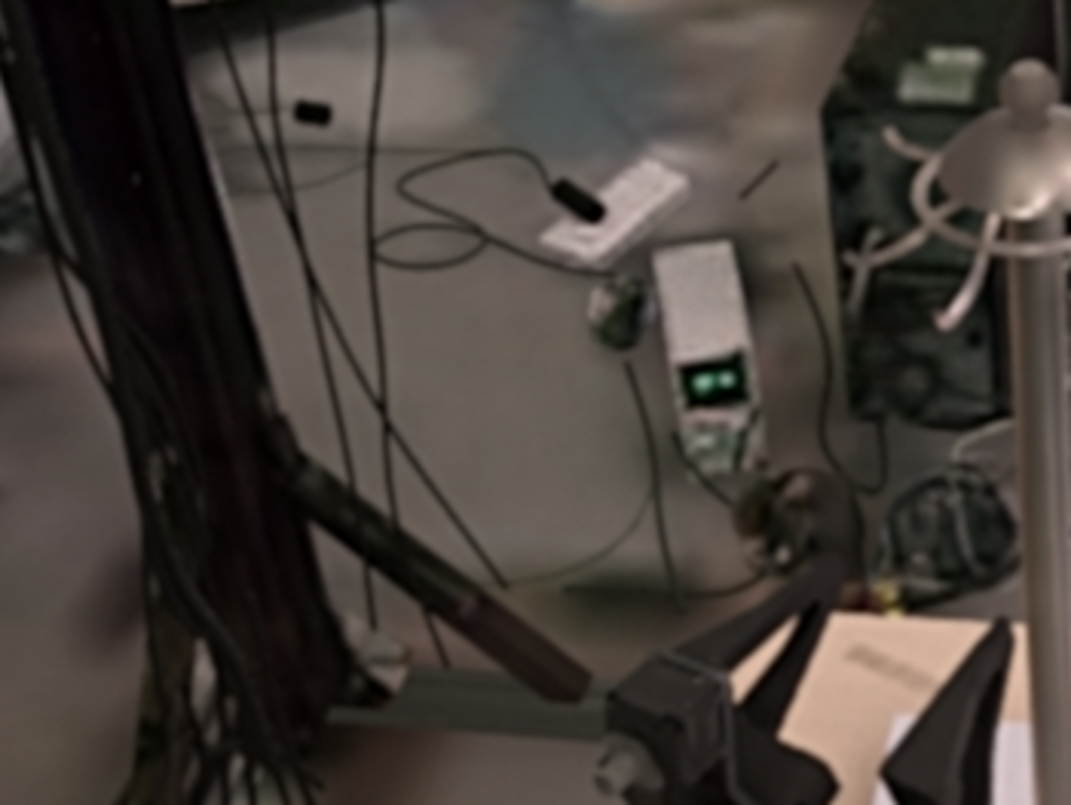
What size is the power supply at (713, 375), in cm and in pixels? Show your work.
Real span ~ 24.5 cm
Edge pixels: (692, 245), (731, 477)
Span in the image = sqrt((731 - 692)**2 + (477 - 245)**2) = 235 px
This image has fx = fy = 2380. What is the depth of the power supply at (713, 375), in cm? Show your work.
Distance from the camera = focal length * real span / span in the image = 2380 * 24.5 / 235 = 248.1 cm
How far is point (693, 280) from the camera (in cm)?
237.2
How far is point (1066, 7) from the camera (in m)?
2.550
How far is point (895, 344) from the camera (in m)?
2.340
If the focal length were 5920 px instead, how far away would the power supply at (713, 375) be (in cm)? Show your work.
Distance from the camera = focal length * real span / span in the image = 5920 * 24.5 / 235 = 617.2 cm
